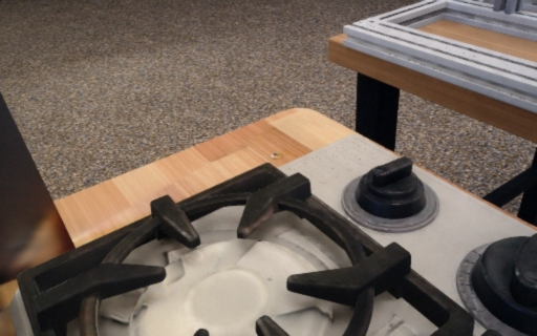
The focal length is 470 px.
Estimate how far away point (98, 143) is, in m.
1.44
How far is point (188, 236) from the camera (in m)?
0.20
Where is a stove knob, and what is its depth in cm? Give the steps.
Pixel: (391, 183)
Opposite edges: (358, 204), (421, 181)
Apparent size = √((421 − 358)² + (204 − 181)²) = 67 px
True size ≈ 3.5 cm
Distance = focal length × true size / apparent size = 470 × 3.5 / 67 = 24.6 cm
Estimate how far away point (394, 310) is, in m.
0.19
